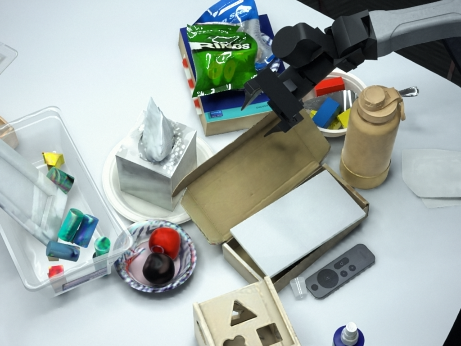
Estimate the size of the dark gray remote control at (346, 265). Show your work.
Real size: about 14.1 cm
Opposite edges: (309, 291), (369, 250)
Apparent size = sqrt((369 - 309)^2 + (291 - 250)^2) = 73 px
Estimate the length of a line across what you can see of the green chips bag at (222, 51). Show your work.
Real size: about 13.6 cm
Opposite edges: (220, 22), (226, 90)
Apparent size = sqrt((226 - 220)^2 + (90 - 22)^2) = 68 px
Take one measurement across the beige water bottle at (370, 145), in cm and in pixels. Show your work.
Real size: about 9.0 cm
Opposite edges: (344, 140), (392, 149)
Apparent size = sqrt((392 - 344)^2 + (149 - 140)^2) = 49 px
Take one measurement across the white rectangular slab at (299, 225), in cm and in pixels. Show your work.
Real size: about 11.8 cm
Opposite edges: (281, 197), (315, 249)
Apparent size = sqrt((315 - 281)^2 + (249 - 197)^2) = 62 px
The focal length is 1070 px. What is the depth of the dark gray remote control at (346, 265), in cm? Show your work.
Depth = focal length * real size / apparent size = 1070 * 14.1 / 73 = 206.7 cm
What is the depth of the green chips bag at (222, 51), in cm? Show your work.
Depth = focal length * real size / apparent size = 1070 * 13.6 / 68 = 214.0 cm
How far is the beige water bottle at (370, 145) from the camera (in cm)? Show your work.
Depth = focal length * real size / apparent size = 1070 * 9.0 / 49 = 196.5 cm
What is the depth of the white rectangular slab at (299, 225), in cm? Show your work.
Depth = focal length * real size / apparent size = 1070 * 11.8 / 62 = 203.6 cm
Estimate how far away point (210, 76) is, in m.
2.047
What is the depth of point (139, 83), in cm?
217.9
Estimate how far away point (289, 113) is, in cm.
176.7
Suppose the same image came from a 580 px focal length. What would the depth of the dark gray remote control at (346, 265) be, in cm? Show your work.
Depth = focal length * real size / apparent size = 580 * 14.1 / 73 = 112.0 cm
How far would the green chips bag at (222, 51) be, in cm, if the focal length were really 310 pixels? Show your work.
Depth = focal length * real size / apparent size = 310 * 13.6 / 68 = 62.0 cm
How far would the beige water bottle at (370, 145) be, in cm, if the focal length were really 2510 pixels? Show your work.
Depth = focal length * real size / apparent size = 2510 * 9.0 / 49 = 461.0 cm
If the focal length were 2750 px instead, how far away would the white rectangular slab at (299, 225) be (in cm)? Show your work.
Depth = focal length * real size / apparent size = 2750 * 11.8 / 62 = 523.4 cm
